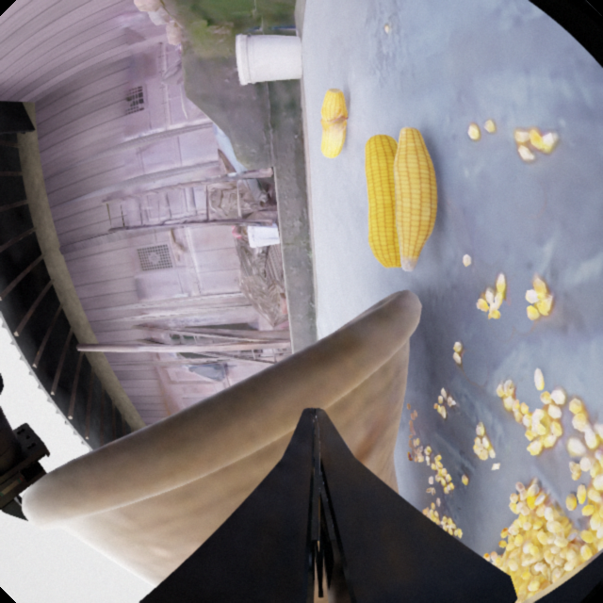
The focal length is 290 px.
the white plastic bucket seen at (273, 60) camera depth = 106.0 centimetres
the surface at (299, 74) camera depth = 115.3 centimetres
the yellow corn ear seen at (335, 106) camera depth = 47.8 centimetres
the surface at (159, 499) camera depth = 12.0 centimetres
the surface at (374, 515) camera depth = 3.7 centimetres
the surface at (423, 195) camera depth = 23.4 centimetres
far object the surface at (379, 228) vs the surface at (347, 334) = The surface at (379, 228)
